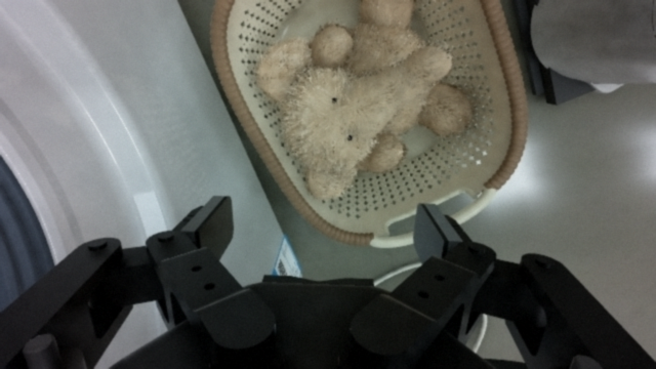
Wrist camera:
Q: What is the current distance between the fingertips and the plush toy seen at (317, 82)?
A: around 18.6 centimetres
Q: Quick one: lateral offset from the jaws to the spot at (567, 17)?
A: right 24.4 centimetres
Q: Shift the hand to face the spot at (419, 29): how much over and up or down?
A: right 11.0 centimetres, then up 11.2 centimetres
Q: How far forward until the jaws are level with the spot at (419, 29)?
A: around 30.1 centimetres
